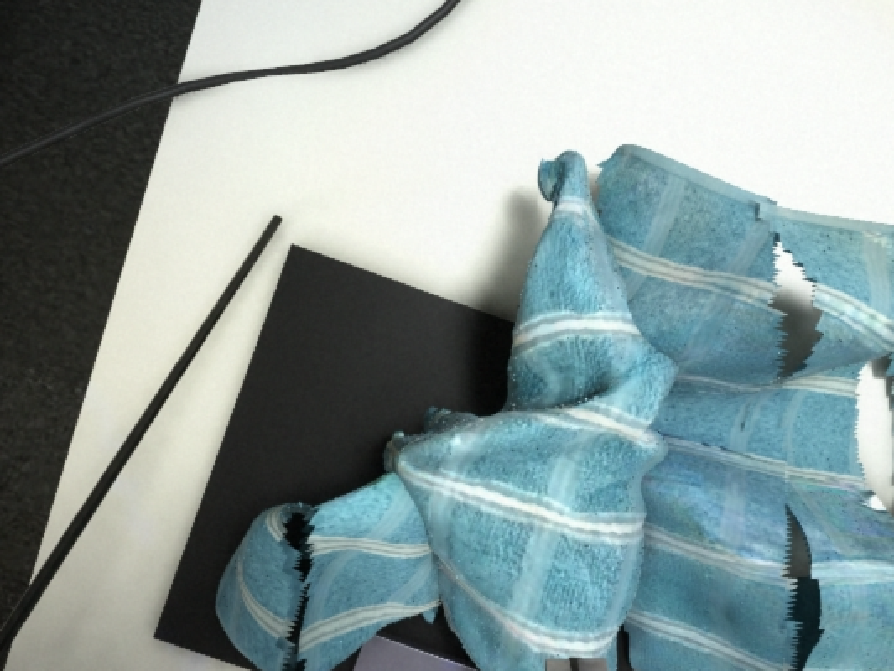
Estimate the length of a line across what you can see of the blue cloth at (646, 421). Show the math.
True span ~ 27.4 cm
Opposite edges: (629, 659), (665, 156)
Apparent span = sqrt((665 - 629)**2 + (659 - 156)**2) = 504 px
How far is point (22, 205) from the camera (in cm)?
111.5
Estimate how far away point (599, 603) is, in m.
0.32
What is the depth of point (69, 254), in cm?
111.8
